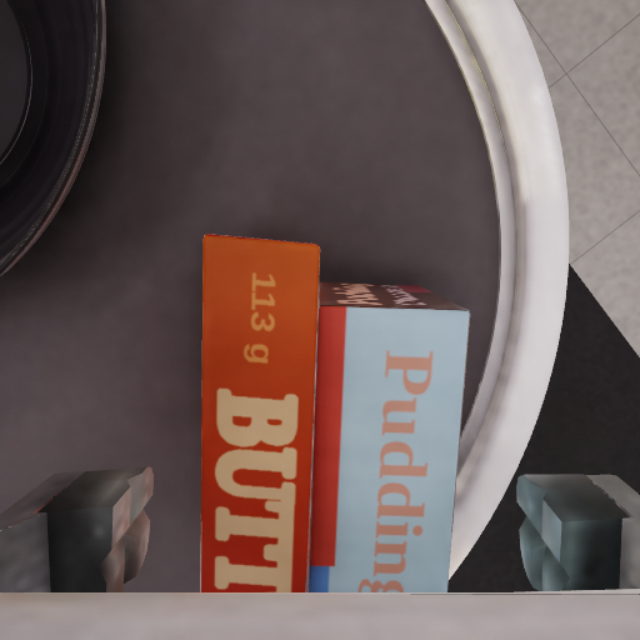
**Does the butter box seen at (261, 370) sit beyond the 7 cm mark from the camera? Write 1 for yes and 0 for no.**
1

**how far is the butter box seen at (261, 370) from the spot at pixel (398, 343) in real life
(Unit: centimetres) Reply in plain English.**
That's roughly 2.7 cm.

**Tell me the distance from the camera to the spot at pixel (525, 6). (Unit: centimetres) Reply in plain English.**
Depth: 103.3 cm.

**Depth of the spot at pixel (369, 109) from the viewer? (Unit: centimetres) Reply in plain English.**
It's roughly 14.6 cm from the lens.

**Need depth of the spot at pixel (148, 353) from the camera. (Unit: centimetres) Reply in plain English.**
I'd say 15.6 cm.

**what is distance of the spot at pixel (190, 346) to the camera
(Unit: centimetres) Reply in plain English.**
The depth is 15.6 cm.

